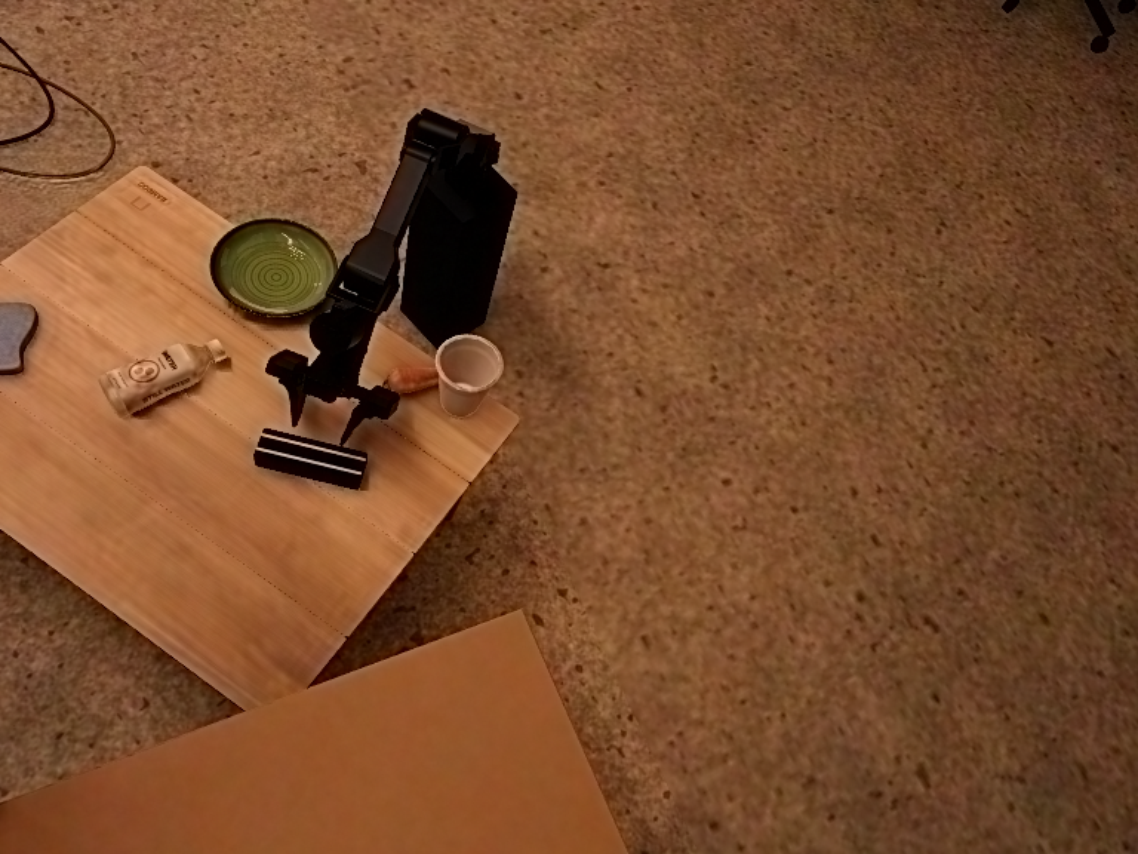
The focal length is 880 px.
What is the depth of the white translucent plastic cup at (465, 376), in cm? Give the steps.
Physical span ≈ 9.4 cm
Opposite edges: (438, 376), (500, 376)
Apparent span = 500 - 438 = 62 px
Depth = focal length × physical span / apparent span = 880 × 9.4 / 62 = 133.4 cm
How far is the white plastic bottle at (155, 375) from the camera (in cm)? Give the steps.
Physical span ≈ 16.0 cm
Opposite edges: (107, 398), (210, 350)
Apparent span = √((210 - 107)² + (398 - 350)²) = 114 px
Depth = focal length × physical span / apparent span = 880 × 16.0 / 114 = 123.5 cm
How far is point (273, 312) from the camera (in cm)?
142.9
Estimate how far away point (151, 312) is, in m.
1.400
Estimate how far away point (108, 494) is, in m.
1.252
